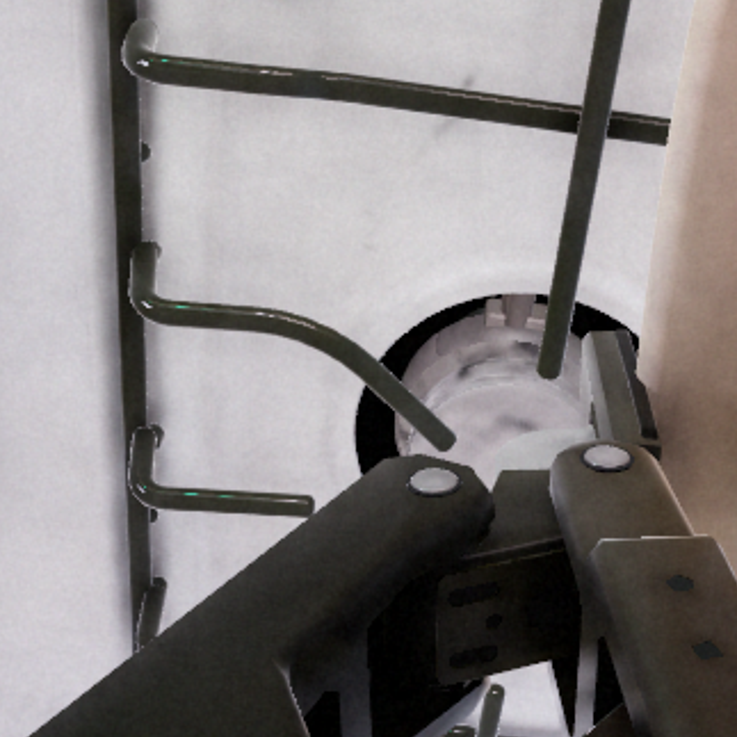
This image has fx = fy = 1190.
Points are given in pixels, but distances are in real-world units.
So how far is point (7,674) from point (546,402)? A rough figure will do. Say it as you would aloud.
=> eight inches
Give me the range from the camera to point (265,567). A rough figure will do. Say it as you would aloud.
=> four inches
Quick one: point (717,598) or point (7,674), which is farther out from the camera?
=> point (7,674)
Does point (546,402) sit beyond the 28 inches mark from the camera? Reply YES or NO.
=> NO
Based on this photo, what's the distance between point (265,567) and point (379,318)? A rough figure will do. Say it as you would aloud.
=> ten inches
